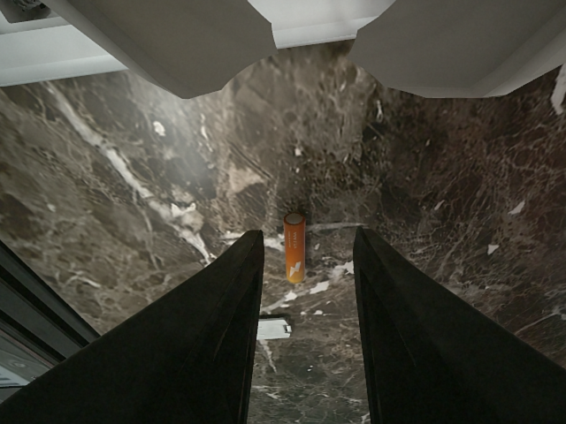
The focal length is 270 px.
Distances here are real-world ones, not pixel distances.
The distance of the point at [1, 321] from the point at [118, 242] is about 12.4 centimeters.
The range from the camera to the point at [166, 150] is 10.9 centimeters.
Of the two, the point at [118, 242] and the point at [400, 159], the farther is the point at [118, 242].
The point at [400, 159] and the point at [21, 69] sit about 12.0 centimeters from each other.
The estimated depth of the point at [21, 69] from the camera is 7.1 centimeters.
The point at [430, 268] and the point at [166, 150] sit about 15.1 centimeters from each other.
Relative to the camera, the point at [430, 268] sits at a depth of 15.1 centimeters.
